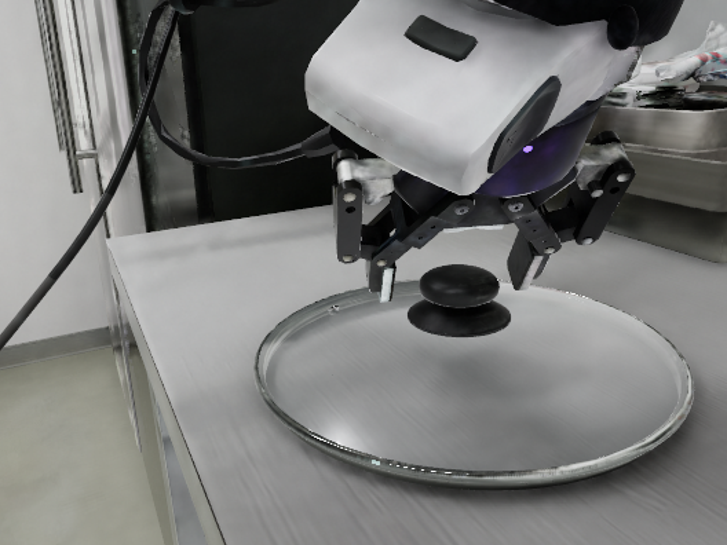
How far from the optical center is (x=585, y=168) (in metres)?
0.299

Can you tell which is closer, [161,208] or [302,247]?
[302,247]

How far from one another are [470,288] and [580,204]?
72mm

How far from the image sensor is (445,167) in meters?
0.181

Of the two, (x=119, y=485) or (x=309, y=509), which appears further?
(x=119, y=485)

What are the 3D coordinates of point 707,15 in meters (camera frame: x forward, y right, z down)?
(0.881, 0.458, -0.345)

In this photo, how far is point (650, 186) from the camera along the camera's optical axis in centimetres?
57.1

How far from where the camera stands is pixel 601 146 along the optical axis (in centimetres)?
30.4

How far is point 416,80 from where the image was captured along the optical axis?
0.603 feet

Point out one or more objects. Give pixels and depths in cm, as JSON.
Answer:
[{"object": "glass pot lid", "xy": [442, 375], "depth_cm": 32.7}, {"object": "large grey tray", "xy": [698, 189], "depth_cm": 52.9}]

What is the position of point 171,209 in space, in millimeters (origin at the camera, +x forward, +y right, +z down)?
(790, -243, -79)

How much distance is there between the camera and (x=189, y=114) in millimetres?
772

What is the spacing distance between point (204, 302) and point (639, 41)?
0.387 m

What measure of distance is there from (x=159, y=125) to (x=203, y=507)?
18.0 centimetres

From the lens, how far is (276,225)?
2.397ft

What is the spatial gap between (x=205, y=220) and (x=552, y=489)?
627 millimetres

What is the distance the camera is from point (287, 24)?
791mm

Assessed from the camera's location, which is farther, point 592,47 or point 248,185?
point 248,185
